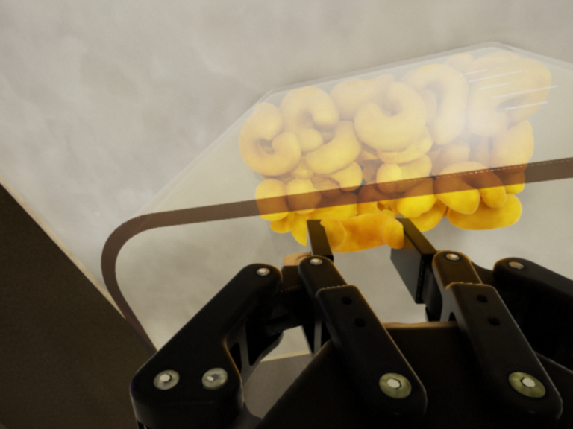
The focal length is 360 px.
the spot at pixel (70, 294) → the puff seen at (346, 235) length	176.6 centimetres
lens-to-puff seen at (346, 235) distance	16.7 centimetres
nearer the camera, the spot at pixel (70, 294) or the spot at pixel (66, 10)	the spot at pixel (66, 10)
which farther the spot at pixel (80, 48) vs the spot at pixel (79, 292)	the spot at pixel (79, 292)
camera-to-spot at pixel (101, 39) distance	21.7 centimetres
